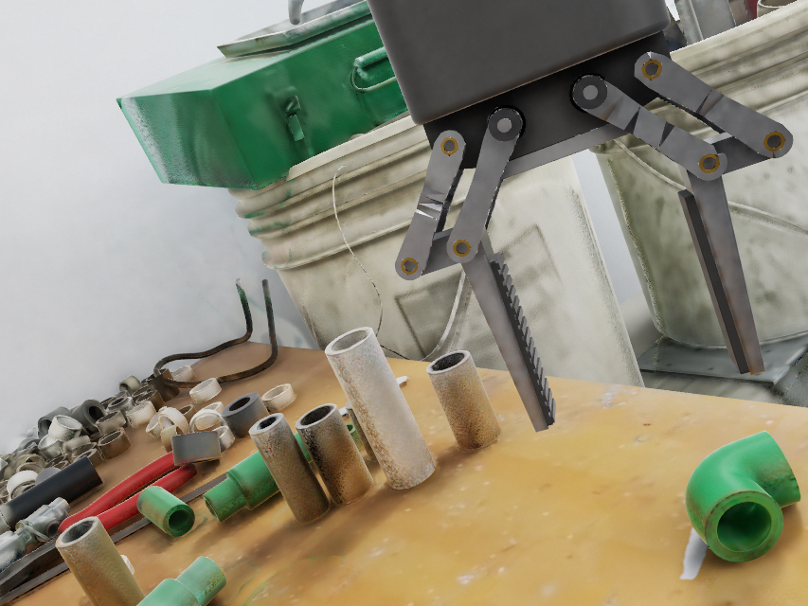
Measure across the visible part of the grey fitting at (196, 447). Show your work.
True span ≈ 3.3 cm
Endpoints: (172, 451), (219, 444)
Span in the image = √((219 - 172)² + (451 - 444)²) = 48 px
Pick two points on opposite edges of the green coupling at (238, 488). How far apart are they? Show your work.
True span ≈ 2.8 cm
Endpoints: (227, 470), (252, 509)
Span in the image = √((252 - 227)² + (509 - 470)²) = 46 px
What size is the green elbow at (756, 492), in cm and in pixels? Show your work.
True span ≈ 4.0 cm
Endpoints: (692, 525), (794, 474)
Span in the image = √((794 - 692)² + (525 - 474)²) = 114 px
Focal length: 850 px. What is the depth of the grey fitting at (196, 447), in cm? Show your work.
Depth = focal length · true span / span in the image = 850 · 3.3 / 48 = 58.4 cm
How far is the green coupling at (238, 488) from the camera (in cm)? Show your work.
Depth = focal length · true span / span in the image = 850 · 2.8 / 46 = 51.7 cm
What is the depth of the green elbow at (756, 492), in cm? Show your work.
Depth = focal length · true span / span in the image = 850 · 4.0 / 114 = 29.8 cm
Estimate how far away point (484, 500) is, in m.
0.409
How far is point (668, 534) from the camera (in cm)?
32.9
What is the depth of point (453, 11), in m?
0.269
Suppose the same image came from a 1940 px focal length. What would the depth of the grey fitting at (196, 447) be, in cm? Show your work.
Depth = focal length · true span / span in the image = 1940 · 3.3 / 48 = 133.4 cm
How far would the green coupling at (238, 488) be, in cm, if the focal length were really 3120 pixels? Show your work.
Depth = focal length · true span / span in the image = 3120 · 2.8 / 46 = 189.9 cm
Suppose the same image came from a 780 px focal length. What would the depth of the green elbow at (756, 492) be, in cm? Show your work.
Depth = focal length · true span / span in the image = 780 · 4.0 / 114 = 27.4 cm
